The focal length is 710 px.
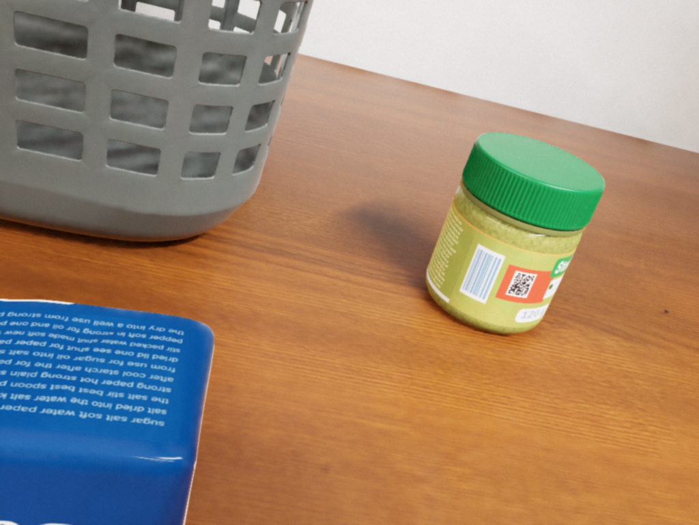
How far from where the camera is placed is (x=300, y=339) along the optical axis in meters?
0.316

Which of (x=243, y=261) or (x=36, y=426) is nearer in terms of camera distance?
(x=36, y=426)

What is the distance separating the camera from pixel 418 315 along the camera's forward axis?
1.175 feet

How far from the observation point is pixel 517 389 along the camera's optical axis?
32.6cm

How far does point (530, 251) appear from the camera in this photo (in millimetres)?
332

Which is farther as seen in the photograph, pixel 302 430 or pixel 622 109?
pixel 622 109

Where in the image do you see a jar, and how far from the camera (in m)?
[519,260], 0.334 m

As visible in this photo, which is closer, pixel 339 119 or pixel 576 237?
pixel 576 237

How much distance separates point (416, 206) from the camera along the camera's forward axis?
18.60 inches

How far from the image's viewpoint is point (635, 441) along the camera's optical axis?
0.316 m

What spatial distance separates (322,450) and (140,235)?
0.447ft

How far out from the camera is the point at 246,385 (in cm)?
28.2

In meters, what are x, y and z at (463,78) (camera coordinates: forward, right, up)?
(0.740, 0.118, 0.190)

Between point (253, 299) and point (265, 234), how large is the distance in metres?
0.064

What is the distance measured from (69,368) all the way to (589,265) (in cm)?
37.3

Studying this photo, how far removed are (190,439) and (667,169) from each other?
2.181 feet

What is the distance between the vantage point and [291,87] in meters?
0.619

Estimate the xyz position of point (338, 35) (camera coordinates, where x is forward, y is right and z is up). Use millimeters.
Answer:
(713, -11, 227)
